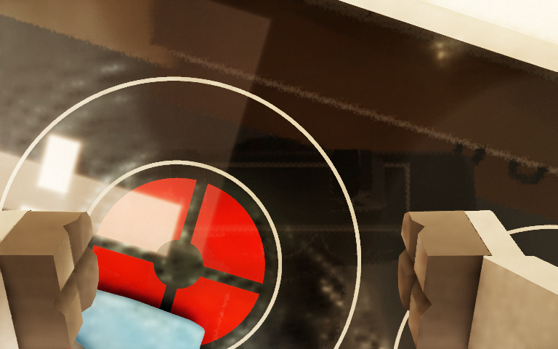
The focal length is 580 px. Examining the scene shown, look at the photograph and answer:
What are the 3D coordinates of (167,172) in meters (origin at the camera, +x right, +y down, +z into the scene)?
(-0.032, -0.001, 0.166)

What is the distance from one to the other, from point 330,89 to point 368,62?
0.042 ft

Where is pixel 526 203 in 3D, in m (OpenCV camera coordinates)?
(0.071, 0.008, 0.167)

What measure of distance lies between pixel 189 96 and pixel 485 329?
10.5cm

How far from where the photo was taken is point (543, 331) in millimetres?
79

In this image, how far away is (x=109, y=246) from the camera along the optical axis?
0.555 feet

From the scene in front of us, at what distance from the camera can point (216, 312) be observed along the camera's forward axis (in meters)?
0.17

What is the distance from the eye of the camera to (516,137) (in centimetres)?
16.5

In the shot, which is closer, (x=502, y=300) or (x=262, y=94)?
(x=502, y=300)

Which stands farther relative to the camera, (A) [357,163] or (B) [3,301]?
(A) [357,163]

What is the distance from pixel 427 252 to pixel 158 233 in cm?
10.0

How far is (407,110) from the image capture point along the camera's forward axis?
0.539 ft

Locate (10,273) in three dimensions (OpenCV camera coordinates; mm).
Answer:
(-40, 15, 88)

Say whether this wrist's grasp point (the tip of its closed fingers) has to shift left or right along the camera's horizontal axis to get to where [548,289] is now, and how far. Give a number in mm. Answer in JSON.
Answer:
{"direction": "right", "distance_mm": 41}

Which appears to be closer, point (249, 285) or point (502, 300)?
point (502, 300)

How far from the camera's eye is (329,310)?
171 mm

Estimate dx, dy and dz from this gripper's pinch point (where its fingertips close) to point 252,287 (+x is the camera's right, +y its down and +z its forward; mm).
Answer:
(-2, 21, 63)

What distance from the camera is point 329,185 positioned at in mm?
167

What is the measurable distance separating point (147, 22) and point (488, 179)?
10.6 centimetres

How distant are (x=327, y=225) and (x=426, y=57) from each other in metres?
0.06

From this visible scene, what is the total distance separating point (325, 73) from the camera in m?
0.16

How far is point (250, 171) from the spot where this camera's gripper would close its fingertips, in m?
0.06

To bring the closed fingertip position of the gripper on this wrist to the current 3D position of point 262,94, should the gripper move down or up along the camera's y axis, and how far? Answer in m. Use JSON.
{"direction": "up", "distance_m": 0.035}

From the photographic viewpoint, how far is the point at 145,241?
0.554 feet
